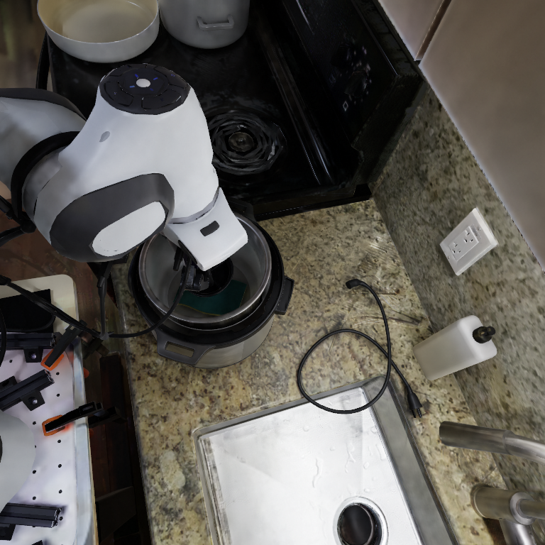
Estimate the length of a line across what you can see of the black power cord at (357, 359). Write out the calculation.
Actual size ≈ 19.2 cm
Edge pixels: (297, 384), (390, 346)
Size in the image = √((390 - 297)² + (384 - 346)²) = 100 px
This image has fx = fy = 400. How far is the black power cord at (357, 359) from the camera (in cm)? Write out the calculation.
Depth = focal length · actual size / size in the image = 400 · 19.2 / 100 = 76.8 cm
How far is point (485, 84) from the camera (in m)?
0.22
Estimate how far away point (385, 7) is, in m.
0.29
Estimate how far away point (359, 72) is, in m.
0.69
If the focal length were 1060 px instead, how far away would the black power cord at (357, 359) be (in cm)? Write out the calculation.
Depth = focal length · actual size / size in the image = 1060 · 19.2 / 100 = 203.5 cm
